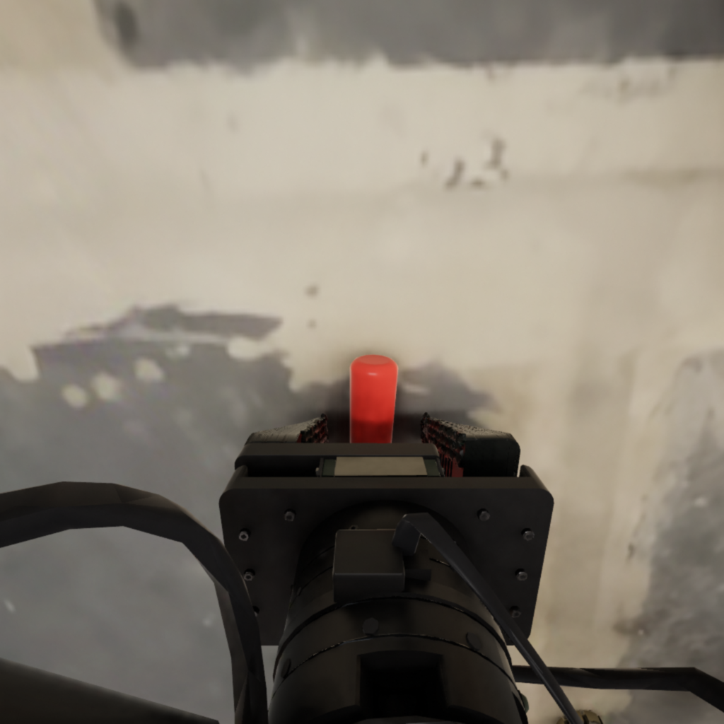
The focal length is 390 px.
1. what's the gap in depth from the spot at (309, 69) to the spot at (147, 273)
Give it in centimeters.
I'd say 2.6 cm.
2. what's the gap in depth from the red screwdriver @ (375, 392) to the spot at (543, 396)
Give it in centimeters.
I'd say 2.9 cm.
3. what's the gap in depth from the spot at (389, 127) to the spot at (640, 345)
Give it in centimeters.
I'd say 3.3 cm.
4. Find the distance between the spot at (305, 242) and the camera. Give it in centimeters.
It's 19.2 cm away.
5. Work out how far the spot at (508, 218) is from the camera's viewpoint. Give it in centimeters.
Looks like 19.0 cm.
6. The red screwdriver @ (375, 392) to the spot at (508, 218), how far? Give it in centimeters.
Approximately 10.7 cm.
